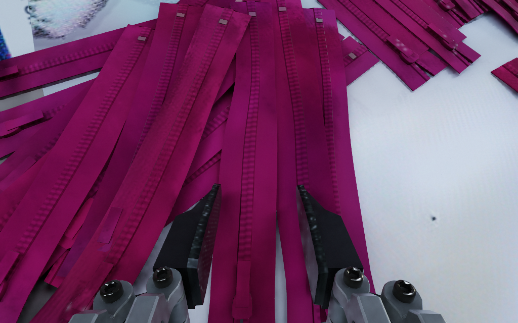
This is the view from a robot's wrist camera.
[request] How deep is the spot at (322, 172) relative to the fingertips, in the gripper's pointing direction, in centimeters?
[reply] 1.5
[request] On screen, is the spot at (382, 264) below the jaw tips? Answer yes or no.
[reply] Yes.
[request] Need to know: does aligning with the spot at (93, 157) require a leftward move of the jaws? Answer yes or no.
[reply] Yes.
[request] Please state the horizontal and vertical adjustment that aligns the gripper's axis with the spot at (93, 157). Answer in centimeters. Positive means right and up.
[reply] -8.9, 1.5
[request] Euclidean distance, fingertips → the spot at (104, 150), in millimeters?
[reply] 86
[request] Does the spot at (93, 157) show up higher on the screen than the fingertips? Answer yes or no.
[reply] Yes.
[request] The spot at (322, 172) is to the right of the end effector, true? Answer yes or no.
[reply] Yes.
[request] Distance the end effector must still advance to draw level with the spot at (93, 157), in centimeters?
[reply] 0.9
